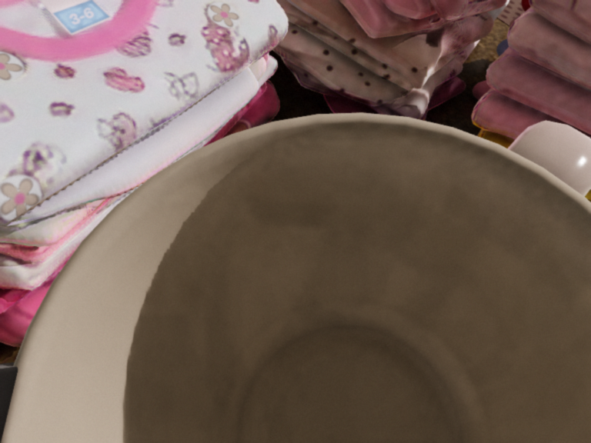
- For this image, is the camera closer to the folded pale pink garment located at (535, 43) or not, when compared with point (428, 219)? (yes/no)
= No
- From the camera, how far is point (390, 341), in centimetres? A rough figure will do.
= 11
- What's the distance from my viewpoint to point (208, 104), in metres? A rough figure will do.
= 0.28
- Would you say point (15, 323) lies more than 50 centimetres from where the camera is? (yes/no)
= No
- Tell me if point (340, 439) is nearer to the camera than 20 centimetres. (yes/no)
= Yes
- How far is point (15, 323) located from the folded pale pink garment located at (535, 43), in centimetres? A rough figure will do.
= 27
